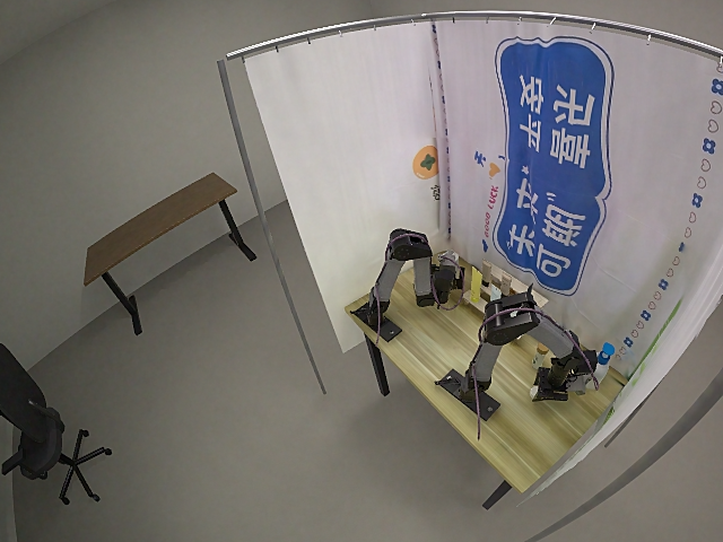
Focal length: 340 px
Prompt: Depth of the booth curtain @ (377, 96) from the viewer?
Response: The booth curtain @ (377, 96) sits about 100.4 centimetres away.

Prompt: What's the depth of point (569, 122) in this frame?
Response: Looks like 69.6 centimetres.

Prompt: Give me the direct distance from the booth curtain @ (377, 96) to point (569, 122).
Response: They're about 59.8 centimetres apart.

